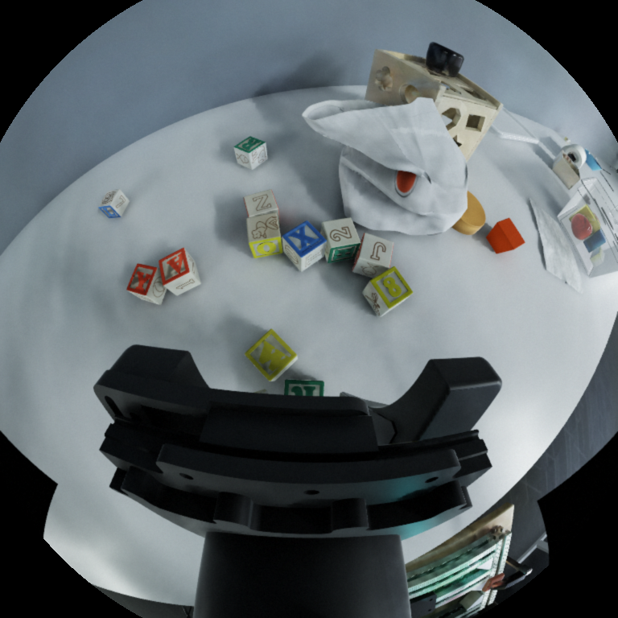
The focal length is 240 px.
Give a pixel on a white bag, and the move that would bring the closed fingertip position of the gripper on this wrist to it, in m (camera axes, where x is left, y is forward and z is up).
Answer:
(378, 170), offset (-0.075, 0.058, 0.202)

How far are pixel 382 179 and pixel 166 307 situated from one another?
256mm

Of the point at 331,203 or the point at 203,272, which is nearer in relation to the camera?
the point at 203,272

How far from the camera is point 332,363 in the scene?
211mm

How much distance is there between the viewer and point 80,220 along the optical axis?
254mm

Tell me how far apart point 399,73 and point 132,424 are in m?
0.387

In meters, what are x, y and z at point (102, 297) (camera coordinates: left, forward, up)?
(0.252, 0.220, 0.014)

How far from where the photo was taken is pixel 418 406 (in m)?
0.056

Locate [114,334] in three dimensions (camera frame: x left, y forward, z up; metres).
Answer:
(0.217, 0.209, -0.028)

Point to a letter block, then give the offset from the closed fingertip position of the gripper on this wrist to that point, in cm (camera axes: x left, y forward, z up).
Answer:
[303,253], offset (0.1, 4.9, 10.7)

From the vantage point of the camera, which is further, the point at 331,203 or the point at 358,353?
the point at 331,203

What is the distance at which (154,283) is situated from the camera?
20.1 cm

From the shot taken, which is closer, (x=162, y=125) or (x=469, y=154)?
(x=469, y=154)

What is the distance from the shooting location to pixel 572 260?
267mm

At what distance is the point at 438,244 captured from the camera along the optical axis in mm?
251

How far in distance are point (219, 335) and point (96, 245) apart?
0.245 m

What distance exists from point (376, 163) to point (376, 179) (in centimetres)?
2.4

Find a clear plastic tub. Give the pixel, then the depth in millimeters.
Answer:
(566, 220), 274 millimeters

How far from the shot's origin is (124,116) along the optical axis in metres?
0.246

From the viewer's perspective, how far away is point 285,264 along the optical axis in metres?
0.236
